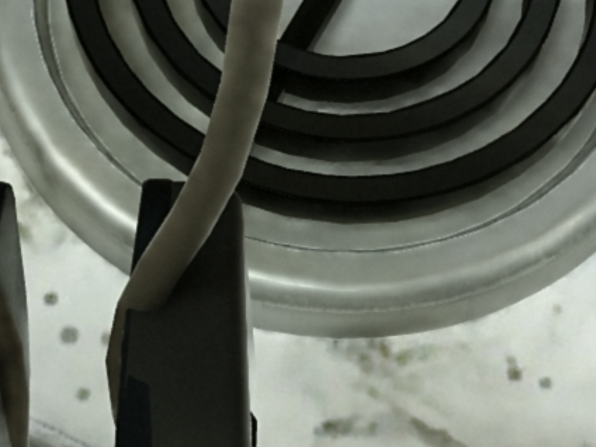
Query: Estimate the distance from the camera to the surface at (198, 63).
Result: I'd estimate 22.7 centimetres.
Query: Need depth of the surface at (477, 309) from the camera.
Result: Its depth is about 22.7 centimetres.
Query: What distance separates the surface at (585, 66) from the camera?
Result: Maybe 23.1 centimetres.
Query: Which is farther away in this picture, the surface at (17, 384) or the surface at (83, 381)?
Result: The surface at (83, 381) lies farther out.
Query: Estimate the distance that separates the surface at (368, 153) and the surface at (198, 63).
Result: Roughly 3.3 centimetres in a straight line.
